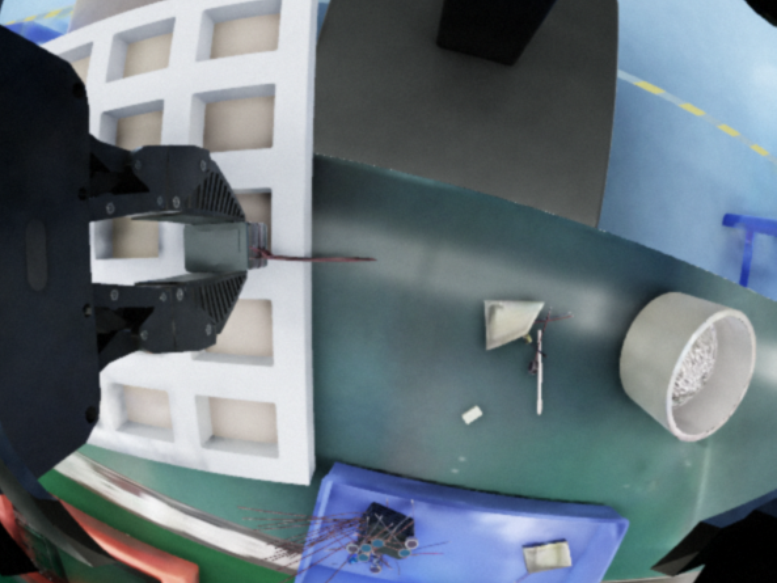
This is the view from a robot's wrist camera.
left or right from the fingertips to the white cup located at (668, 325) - Right.
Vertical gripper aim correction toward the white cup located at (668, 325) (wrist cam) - Down.
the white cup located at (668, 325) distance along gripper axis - 0.015 m.
